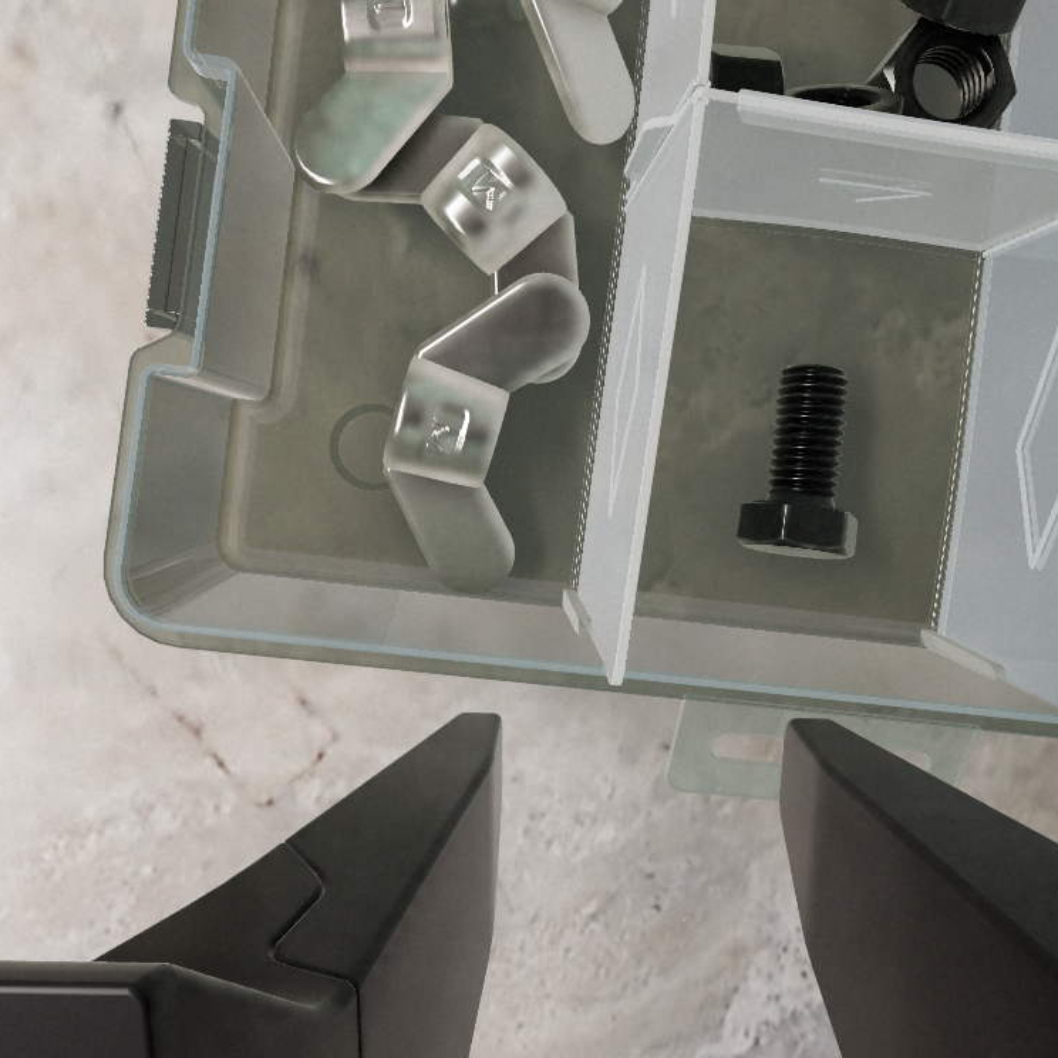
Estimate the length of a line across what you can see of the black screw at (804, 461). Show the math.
Real size ≈ 3.2 cm
Opposite edges: (794, 555), (815, 364)
Size in pixels = √((815 − 794)² + (555 − 364)²) = 192 px
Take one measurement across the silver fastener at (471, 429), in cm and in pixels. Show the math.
Real size ≈ 5.0 cm
Opposite edges: (428, 565), (521, 278)
Size in pixels = √((521 − 428)² + (565 − 278)²) = 302 px
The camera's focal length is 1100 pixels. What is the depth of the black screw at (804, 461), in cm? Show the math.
Distance from the camera = focal length × real size ÷ size in pixels = 1100 × 3.2 ÷ 192 = 18.3 cm
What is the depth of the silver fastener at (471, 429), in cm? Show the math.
Distance from the camera = focal length × real size ÷ size in pixels = 1100 × 5.0 ÷ 302 = 18.2 cm
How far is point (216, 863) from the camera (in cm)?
19.1
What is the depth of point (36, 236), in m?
0.184
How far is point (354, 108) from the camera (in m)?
0.169
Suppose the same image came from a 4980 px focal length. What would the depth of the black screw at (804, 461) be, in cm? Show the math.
Distance from the camera = focal length × real size ÷ size in pixels = 4980 × 3.2 ÷ 192 = 83.0 cm
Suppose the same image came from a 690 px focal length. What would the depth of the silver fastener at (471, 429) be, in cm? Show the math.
Distance from the camera = focal length × real size ÷ size in pixels = 690 × 5.0 ÷ 302 = 11.4 cm
